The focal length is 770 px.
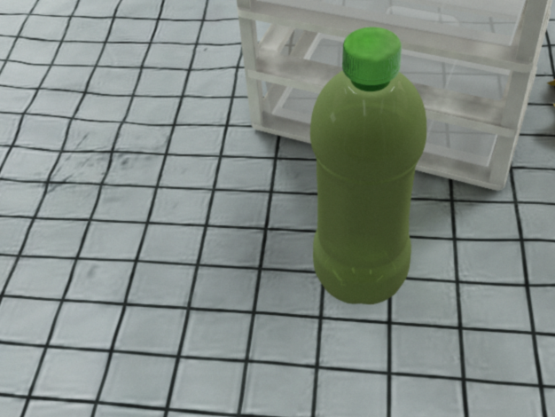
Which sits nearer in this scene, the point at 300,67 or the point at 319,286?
the point at 319,286

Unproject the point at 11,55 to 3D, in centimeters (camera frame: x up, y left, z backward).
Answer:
(15.3, 26.8, -75.7)

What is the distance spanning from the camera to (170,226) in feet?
2.000

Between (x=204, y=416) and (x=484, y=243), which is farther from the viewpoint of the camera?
(x=484, y=243)

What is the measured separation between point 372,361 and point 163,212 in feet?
0.674

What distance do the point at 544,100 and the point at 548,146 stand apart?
56 mm

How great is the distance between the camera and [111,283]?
576 millimetres

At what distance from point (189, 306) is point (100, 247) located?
9.3 cm

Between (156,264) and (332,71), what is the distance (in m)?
0.206

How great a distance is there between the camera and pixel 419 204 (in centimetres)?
61.2

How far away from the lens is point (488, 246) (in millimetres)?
581

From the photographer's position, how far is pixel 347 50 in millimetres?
409

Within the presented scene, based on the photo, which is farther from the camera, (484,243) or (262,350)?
(484,243)

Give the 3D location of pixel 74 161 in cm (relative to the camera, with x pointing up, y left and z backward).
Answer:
(4.1, 17.6, -66.3)

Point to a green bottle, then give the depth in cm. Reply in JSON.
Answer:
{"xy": [375, 192], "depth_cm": 45.9}

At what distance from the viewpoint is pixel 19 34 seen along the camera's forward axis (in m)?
0.779

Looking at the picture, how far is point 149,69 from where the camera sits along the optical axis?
73.7cm

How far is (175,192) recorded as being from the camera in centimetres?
63.3
